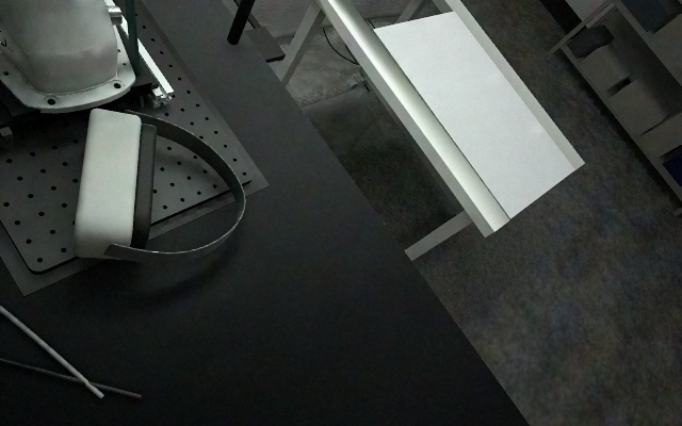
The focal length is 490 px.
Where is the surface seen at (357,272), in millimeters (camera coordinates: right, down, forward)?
(25, 89, 743)

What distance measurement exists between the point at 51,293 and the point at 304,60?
2022 mm

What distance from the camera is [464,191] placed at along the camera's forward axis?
1467 mm

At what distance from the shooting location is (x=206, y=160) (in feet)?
2.23

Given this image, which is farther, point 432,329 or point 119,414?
point 432,329

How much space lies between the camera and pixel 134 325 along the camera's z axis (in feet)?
1.87

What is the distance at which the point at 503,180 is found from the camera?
156.2cm

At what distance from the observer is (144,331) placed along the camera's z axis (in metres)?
0.57

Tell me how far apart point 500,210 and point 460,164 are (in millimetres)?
183

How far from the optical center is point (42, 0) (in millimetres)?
529

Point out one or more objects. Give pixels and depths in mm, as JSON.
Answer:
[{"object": "headset", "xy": [115, 184], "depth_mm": 540}]

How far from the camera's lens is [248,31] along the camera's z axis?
2.923 ft

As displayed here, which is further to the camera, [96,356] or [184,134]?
[184,134]

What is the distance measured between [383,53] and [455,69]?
11.67 inches

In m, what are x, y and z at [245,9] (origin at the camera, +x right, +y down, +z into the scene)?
(-0.149, -0.319, 0.770)

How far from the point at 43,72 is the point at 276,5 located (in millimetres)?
1702

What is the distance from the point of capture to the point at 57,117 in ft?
2.03

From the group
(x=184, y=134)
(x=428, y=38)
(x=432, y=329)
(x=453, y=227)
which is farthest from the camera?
(x=428, y=38)
